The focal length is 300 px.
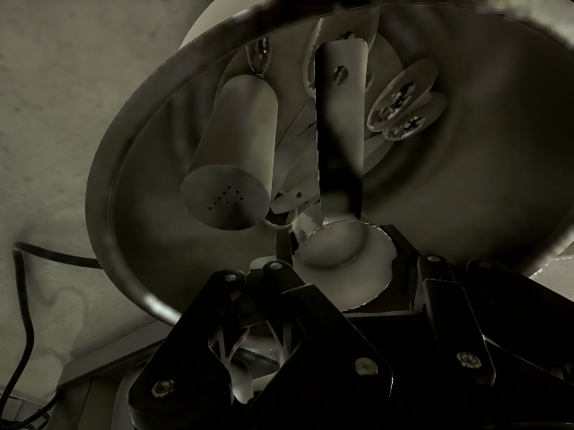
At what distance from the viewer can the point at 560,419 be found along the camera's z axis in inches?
2.61

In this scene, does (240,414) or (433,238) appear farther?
(433,238)

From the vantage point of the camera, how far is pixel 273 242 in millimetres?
215

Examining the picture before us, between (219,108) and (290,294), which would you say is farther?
(219,108)

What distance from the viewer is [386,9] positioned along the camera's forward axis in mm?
141

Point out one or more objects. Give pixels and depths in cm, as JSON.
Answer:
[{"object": "power cord", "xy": [14, 247], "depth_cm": 21.9}, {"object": "metal cylinder", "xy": [226, 153], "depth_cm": 10.3}, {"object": "metal scoop", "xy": [347, 270], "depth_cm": 17.9}]

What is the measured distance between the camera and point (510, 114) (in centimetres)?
12.4

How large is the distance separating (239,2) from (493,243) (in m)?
0.147

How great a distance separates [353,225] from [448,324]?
0.300 feet

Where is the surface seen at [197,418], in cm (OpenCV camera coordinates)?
(-2.1, 4.8, 7.1)

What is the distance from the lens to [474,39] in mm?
120

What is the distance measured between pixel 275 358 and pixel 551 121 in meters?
0.373

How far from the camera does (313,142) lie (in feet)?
0.624

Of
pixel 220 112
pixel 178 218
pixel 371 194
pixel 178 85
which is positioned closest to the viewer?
pixel 178 85

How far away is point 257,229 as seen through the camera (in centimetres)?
21.7

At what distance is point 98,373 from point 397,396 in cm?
40.2

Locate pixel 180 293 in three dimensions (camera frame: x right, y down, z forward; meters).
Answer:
(-0.050, 0.037, 0.143)

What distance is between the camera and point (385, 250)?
157mm
